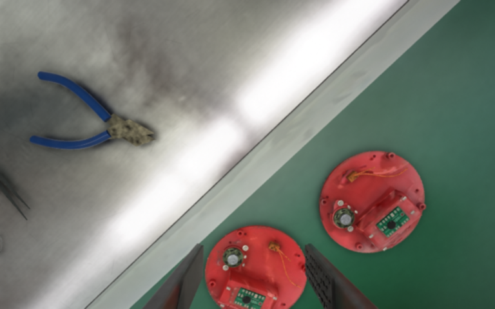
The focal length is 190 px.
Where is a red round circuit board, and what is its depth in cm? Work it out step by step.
Pixel: (374, 189)
Edges: (333, 239), (409, 163)
Apparent size = sqrt((409 - 333)**2 + (239 - 163)**2) = 107 px
Real size ~ 12.7 cm
Depth = focal length * real size / apparent size = 190 * 12.7 / 107 = 22.6 cm
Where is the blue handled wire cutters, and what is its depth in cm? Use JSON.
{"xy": [134, 136], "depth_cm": 20.7}
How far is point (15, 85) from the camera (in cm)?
20.7
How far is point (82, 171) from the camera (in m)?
0.220
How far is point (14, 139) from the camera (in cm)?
21.4
